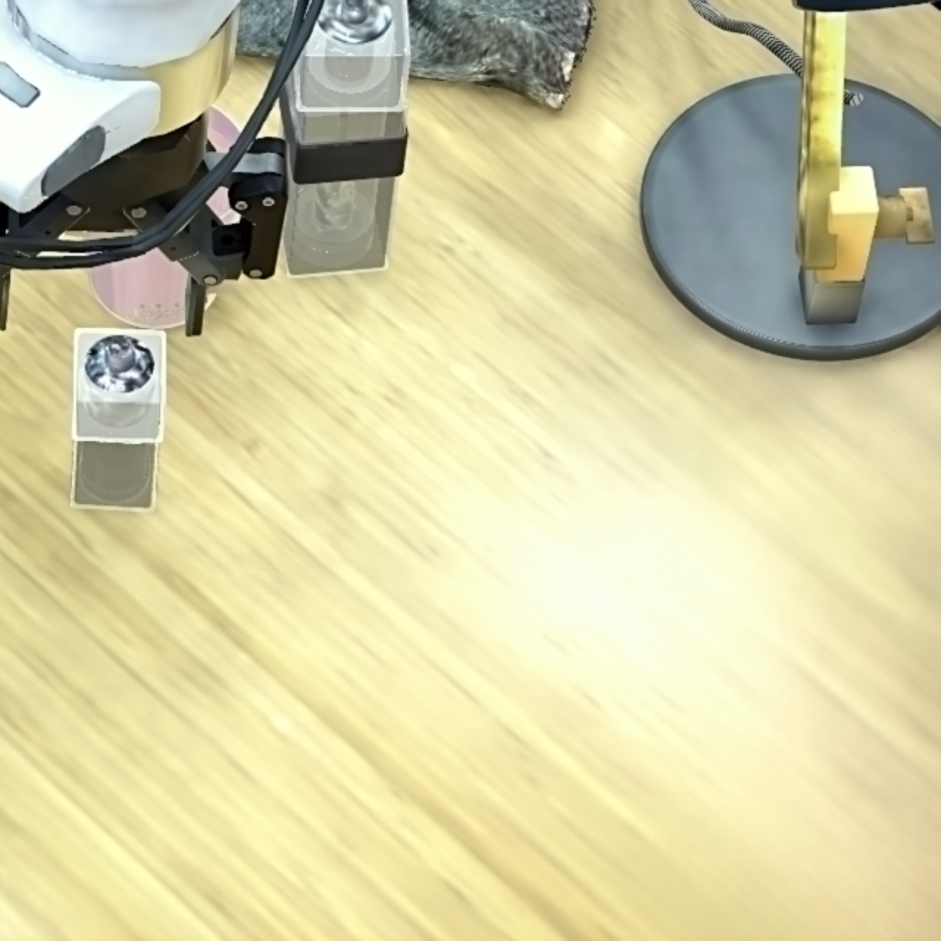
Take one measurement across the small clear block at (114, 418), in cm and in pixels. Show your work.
Real size ≈ 3.7 cm
Edge pixels: (72, 418), (164, 420)
Apparent size = √((164 - 72)² + (420 - 418)²) = 92 px
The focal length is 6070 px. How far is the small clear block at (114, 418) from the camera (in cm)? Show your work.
Distance = focal length · real size / apparent size = 6070 · 3.7 / 92 = 244.1 cm
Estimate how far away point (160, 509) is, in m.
2.514
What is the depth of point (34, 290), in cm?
257.3
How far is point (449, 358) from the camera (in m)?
2.563
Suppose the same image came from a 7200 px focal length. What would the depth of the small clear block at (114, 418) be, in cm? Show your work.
Distance = focal length · real size / apparent size = 7200 · 3.7 / 92 = 289.6 cm
